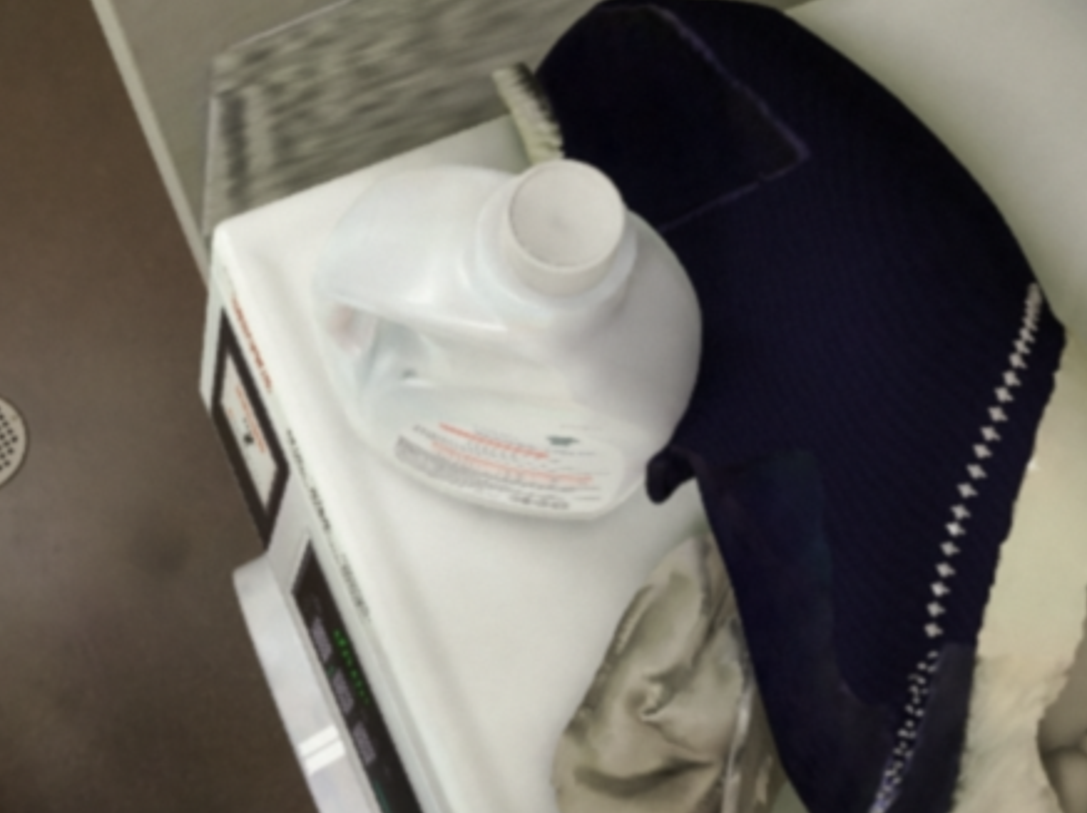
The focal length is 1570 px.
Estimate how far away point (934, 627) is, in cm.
72.3
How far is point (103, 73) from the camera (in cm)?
211.3
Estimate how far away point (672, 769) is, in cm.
77.8
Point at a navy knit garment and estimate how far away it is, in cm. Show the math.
Position in the image: (924, 538)
Edge pixels: (706, 515), (1074, 333)
Span in pixels = sqrt((1074 - 706)**2 + (515 - 333)**2) = 411 px
True span ~ 20.3 cm
Distance from the camera = focal length * true span / span in pixels = 1570 * 20.3 / 411 = 77.5 cm
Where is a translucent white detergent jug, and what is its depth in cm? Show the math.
Position in the image: (444, 384)
Edge pixels: (311, 283), (690, 397)
Span in pixels = sqrt((690 - 311)**2 + (397 - 283)**2) = 396 px
True span ~ 17.1 cm
Distance from the camera = focal length * true span / span in pixels = 1570 * 17.1 / 396 = 67.8 cm
